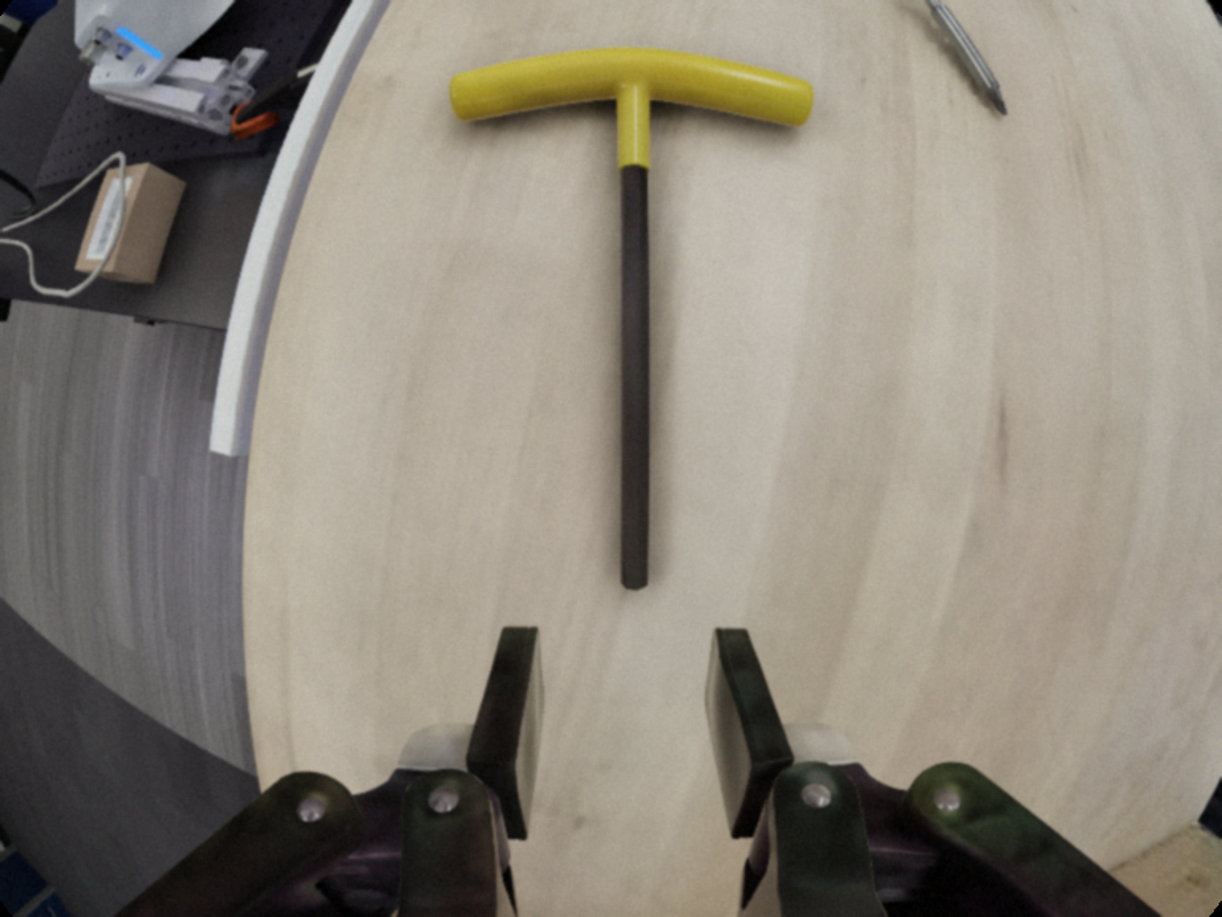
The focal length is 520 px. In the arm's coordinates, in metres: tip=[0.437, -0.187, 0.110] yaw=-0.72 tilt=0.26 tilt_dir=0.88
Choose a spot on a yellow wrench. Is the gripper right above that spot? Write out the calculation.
Yellow wrench: pixel (696, 74)
Spot straight below the gripper: (622, 582)
Error right in the picture ≈ 0.026 m
Error up in the picture ≈ 0.170 m
Picture right, in the arm's axes = (cos(yaw), sin(yaw)) = (cos(-0.72), sin(-0.72)) = (0.752, -0.659)
Picture up, in the arm's axes = (-sin(yaw), cos(yaw)) = (0.659, 0.752)
Move = error right * picture right + error up * picture up = 0.026 * (0.752, -0.659) + 0.170 * (0.659, 0.752) = (0.132, 0.111) m
Goal = tip + move = (0.437, -0.187) + (0.132, 0.111) = (0.569, -0.076) m
Distance to move = sqrt(0.132^2 + 0.111^2) = 0.172 m
Lined up (within 0.02 m)? 0.172 >= 0.02, so no
